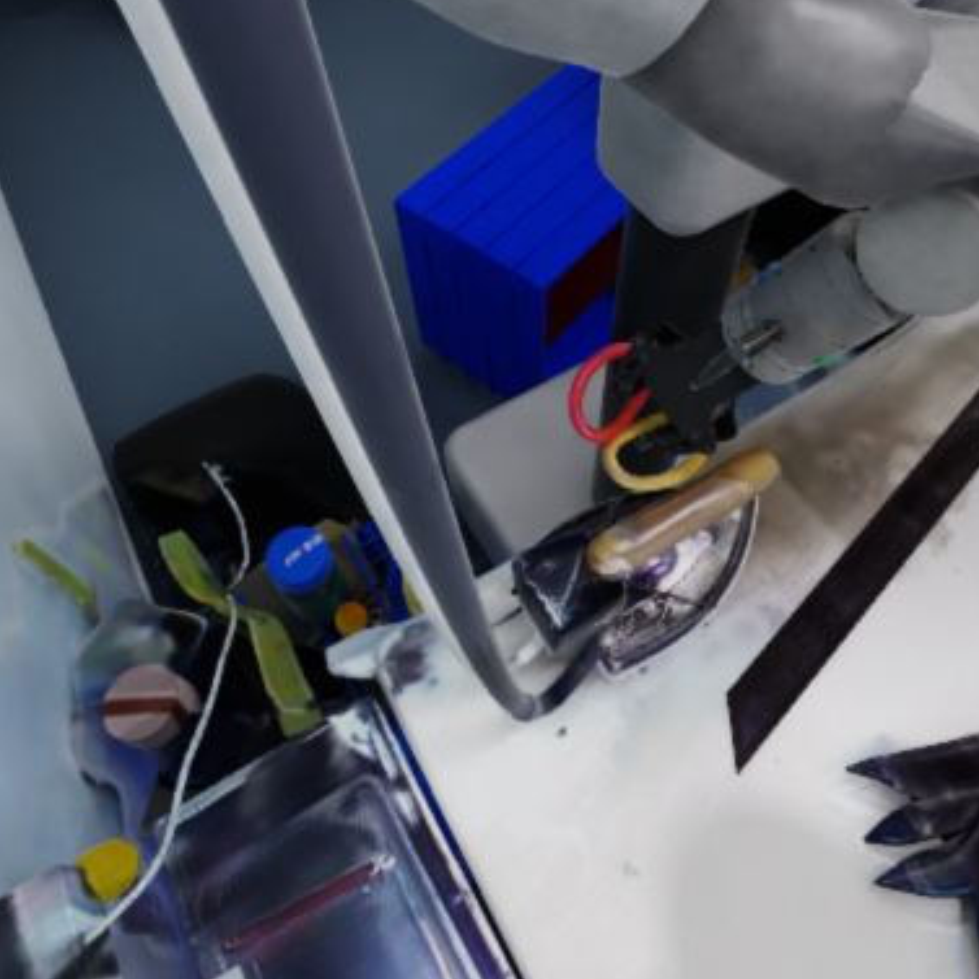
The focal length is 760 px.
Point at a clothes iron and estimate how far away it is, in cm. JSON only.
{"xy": [637, 595], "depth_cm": 65.0}
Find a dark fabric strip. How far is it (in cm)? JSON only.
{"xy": [855, 572], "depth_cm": 68.5}
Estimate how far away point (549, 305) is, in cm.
183.6
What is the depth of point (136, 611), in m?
0.998
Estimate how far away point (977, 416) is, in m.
0.763
